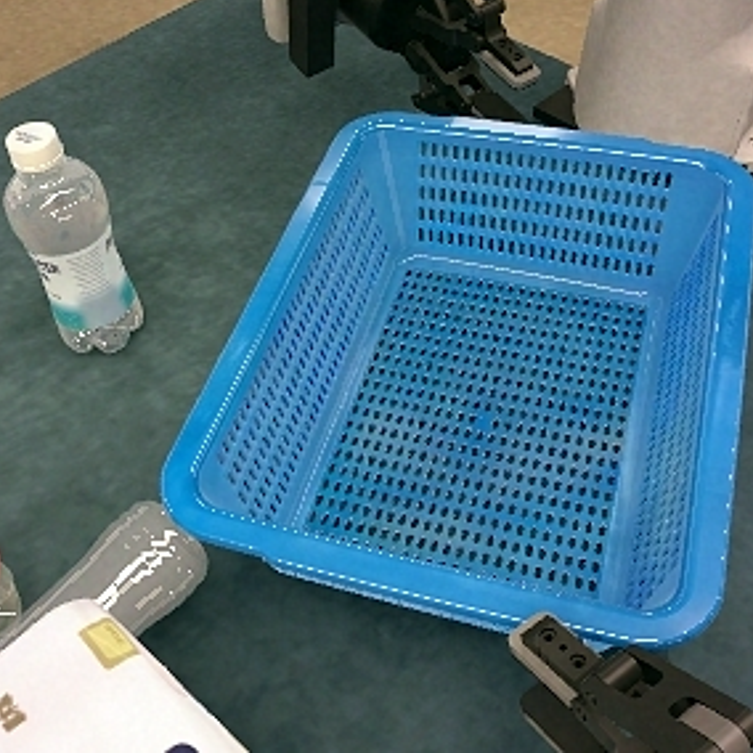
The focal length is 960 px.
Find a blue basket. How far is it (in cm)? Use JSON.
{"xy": [703, 399], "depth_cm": 48.1}
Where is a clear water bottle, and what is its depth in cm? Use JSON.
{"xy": [94, 287], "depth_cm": 61.9}
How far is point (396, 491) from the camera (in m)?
0.572
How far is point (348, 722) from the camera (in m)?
0.488
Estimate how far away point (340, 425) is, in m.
0.607
